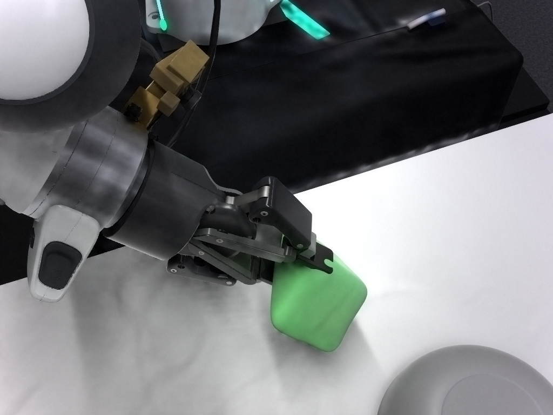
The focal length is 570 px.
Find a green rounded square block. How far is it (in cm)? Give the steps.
Position in the image: (324, 300)
Opposite edges: (273, 275), (355, 316)
Size in pixels = sqrt((355 - 273)^2 + (316 - 275)^2) = 92 px
Physical size: about 8.0 cm
Distance = focal length * physical size / size in pixels = 570 * 8.0 / 92 = 49.6 cm
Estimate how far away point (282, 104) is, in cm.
67.3
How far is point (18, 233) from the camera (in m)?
1.536
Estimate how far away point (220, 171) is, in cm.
64.1
